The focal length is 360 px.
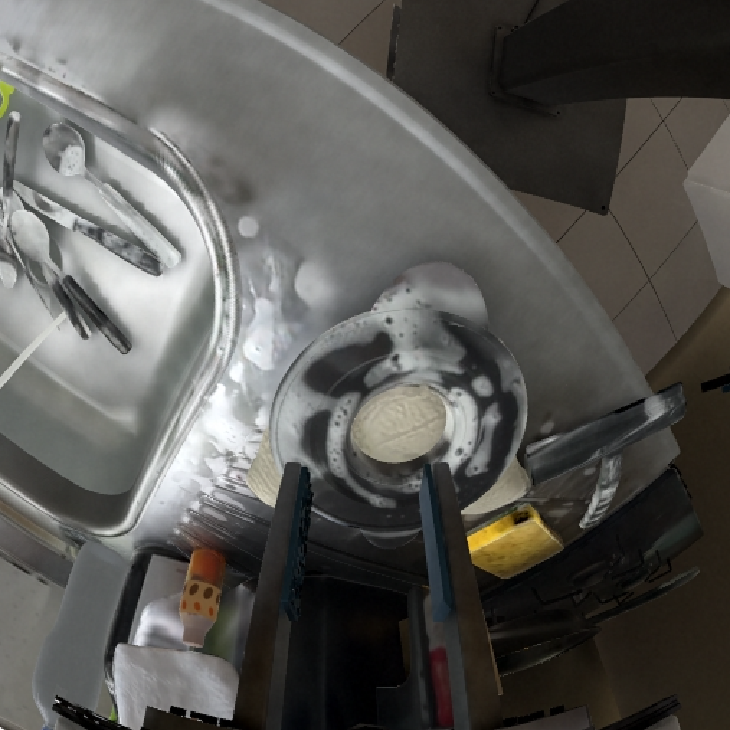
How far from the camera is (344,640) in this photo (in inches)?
9.14

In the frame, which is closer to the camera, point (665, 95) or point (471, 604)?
point (471, 604)

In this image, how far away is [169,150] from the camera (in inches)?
4.73

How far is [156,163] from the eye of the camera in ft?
0.400

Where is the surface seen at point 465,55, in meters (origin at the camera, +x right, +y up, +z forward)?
(0.203, 0.625, 0.529)

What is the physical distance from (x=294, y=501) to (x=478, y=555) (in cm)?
22.4

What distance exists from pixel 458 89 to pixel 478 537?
76.6cm

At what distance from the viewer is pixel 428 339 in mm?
157

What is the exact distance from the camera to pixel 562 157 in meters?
0.646

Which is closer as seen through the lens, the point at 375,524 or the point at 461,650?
the point at 461,650

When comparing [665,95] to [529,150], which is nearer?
[665,95]

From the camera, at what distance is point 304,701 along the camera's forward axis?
18.1 cm

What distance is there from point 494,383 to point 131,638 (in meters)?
0.326

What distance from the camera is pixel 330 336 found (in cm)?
15.1

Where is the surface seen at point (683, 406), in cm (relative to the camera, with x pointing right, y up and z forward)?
(24.5, -3.2, 20.4)

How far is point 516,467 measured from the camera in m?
0.229

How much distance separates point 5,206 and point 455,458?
1.428ft

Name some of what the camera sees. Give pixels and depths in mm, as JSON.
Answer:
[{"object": "steel sink basin", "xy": [225, 330], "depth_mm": 166}, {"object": "silver spoon", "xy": [3, 251], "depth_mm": 231}, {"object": "black pan", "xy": [524, 644], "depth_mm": 330}, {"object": "black ring", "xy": [447, 346], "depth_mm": 159}, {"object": "dark grey squeegee", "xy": [615, 425], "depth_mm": 213}, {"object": "table knife", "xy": [138, 261], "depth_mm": 260}]
